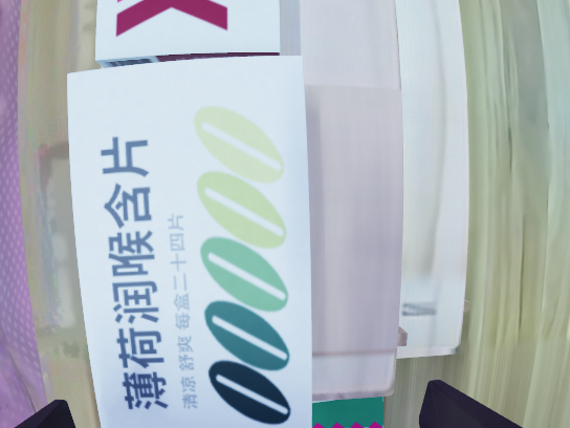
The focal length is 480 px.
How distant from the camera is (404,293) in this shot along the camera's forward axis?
306mm

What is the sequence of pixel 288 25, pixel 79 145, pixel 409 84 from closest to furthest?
pixel 79 145
pixel 288 25
pixel 409 84

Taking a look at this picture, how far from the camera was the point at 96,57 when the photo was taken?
0.150 m

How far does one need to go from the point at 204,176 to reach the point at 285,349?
64mm

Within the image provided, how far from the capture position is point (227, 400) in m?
0.157

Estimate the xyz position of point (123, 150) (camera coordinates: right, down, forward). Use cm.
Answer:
(-5.2, -2.2, 14.9)

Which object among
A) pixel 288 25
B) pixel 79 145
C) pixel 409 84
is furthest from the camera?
pixel 409 84

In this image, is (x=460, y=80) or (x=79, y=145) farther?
(x=460, y=80)

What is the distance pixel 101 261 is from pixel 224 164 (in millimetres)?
52

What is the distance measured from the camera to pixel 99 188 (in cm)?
14.9

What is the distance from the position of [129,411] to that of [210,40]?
0.435 feet

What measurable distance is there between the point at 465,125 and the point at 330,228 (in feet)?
0.445

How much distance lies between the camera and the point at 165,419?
155 millimetres

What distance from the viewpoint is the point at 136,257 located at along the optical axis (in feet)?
0.496

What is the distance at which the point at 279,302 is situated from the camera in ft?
0.514

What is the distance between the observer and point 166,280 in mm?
153

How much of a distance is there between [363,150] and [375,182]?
0.017m

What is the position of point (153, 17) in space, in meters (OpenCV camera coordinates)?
(-0.043, -0.068, 0.151)

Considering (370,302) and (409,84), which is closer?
(370,302)

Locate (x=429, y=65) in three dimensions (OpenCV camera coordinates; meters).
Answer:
(0.095, -0.099, 0.298)

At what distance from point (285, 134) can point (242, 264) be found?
4.4 centimetres

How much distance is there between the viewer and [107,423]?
153 millimetres

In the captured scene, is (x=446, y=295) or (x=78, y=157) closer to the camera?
(x=78, y=157)
